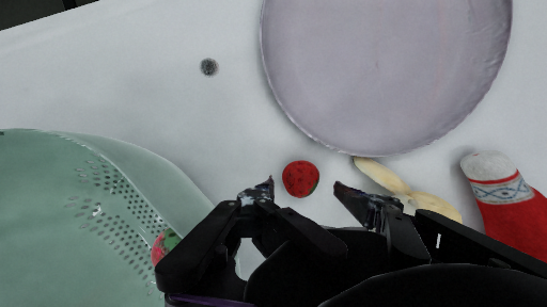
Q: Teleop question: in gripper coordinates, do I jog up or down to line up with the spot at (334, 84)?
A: The gripper should go up.
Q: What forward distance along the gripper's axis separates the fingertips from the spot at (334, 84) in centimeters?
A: 1.7 cm forward.
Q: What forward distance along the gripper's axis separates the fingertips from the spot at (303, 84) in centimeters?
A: 1.7 cm forward.
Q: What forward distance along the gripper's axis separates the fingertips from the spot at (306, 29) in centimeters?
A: 1.6 cm forward.
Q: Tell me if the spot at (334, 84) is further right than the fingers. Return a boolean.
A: True
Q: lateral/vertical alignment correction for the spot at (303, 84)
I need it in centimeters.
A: Correction is 0.3 cm right and 11.7 cm up.
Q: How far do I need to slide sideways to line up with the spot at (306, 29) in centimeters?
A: Estimate: 0.4 cm right.
